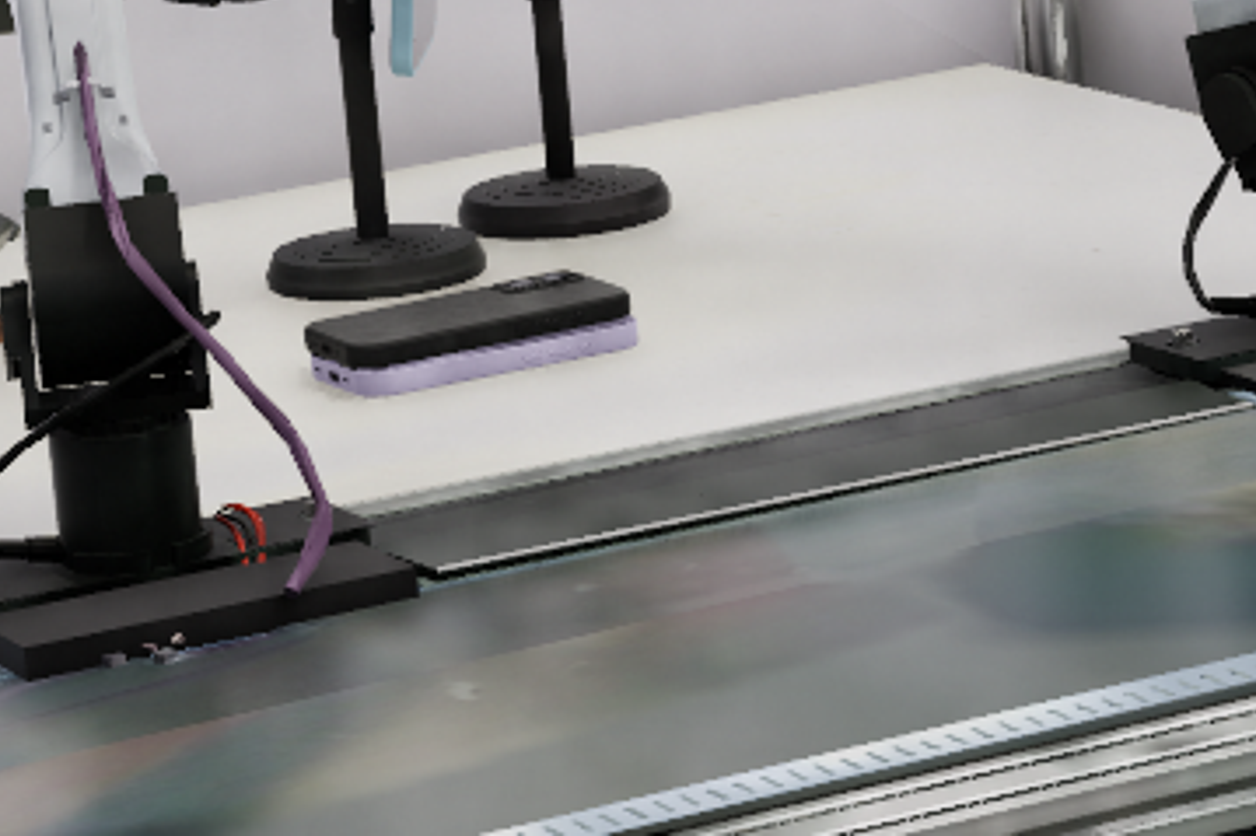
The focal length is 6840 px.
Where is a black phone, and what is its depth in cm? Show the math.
Position in the image: (537, 299)
Edge pixels: (307, 352), (625, 287)
Size in the image = √((625 − 307)² + (352 − 287)²) = 325 px
Real size ≈ 16.0 cm
Depth = focal length × real size ÷ size in the image = 6840 × 16.0 ÷ 325 = 336.7 cm
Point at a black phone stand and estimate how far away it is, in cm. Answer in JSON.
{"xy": [558, 190], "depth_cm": 362.6}
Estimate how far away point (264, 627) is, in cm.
286.2
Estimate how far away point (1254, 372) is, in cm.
309.4
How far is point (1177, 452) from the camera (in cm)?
299.4
